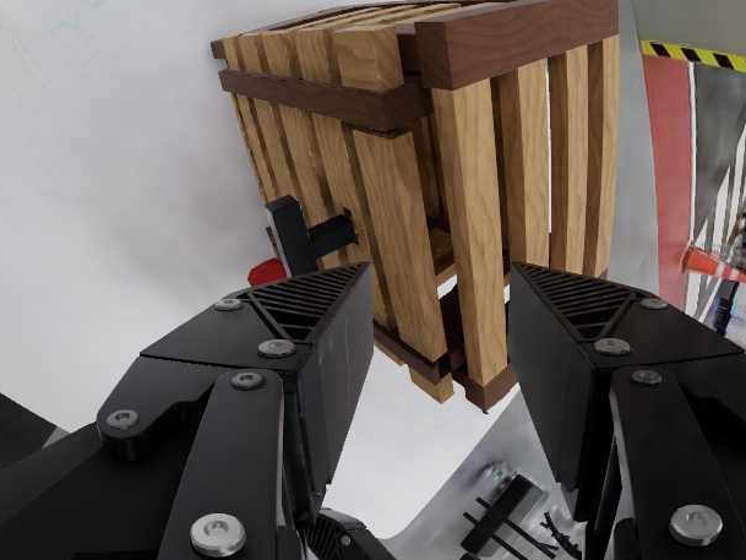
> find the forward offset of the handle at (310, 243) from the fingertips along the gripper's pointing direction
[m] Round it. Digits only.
0.06
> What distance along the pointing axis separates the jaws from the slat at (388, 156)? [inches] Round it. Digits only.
1
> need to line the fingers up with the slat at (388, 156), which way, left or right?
left
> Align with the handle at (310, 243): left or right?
left
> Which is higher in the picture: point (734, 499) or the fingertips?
the fingertips
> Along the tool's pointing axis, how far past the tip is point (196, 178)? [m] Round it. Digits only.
0.18
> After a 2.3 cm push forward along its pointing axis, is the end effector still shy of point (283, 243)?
yes
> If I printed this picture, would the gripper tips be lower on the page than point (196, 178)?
yes
